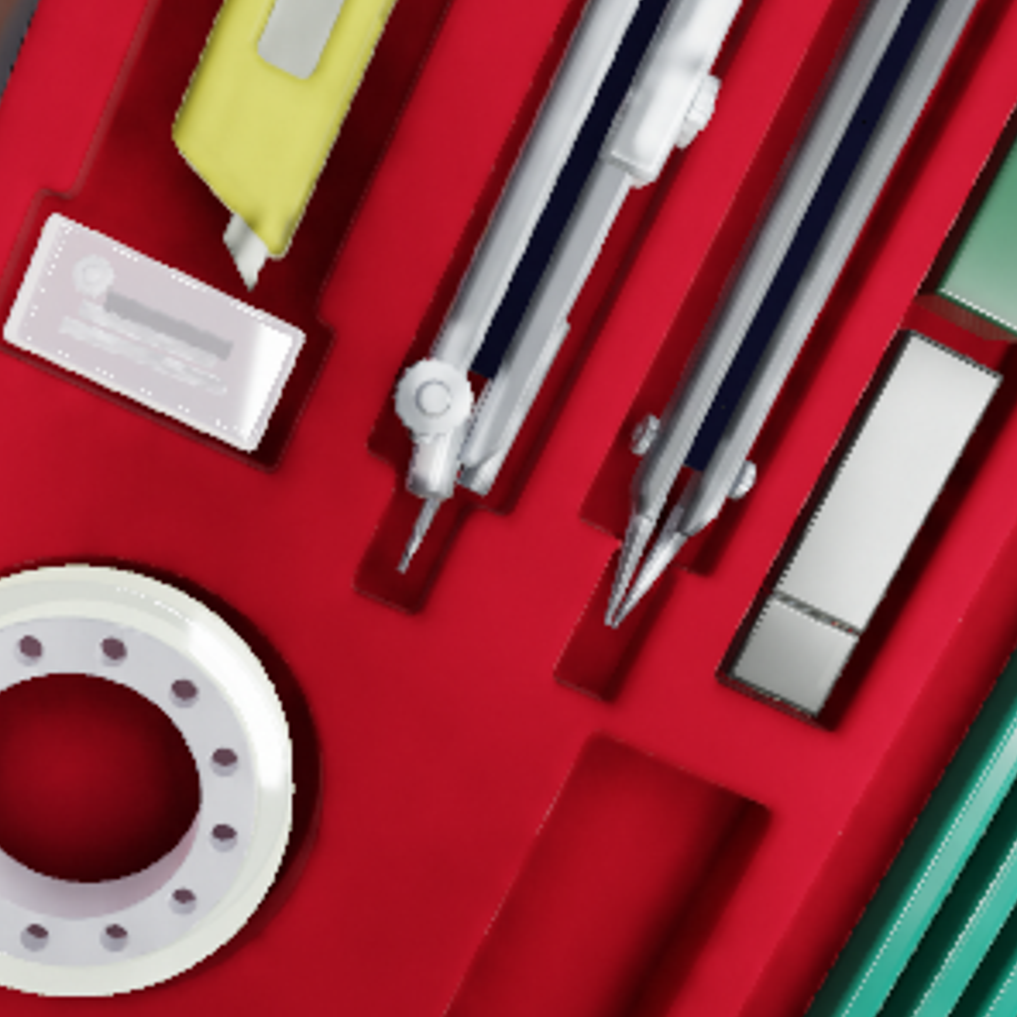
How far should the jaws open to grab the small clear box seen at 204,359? Approximately 1.3 cm.
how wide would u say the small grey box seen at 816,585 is Approximately 1.2 cm.
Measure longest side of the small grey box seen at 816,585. Approximately 3.9 cm.
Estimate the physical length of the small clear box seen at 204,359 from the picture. Approximately 2.6 cm.
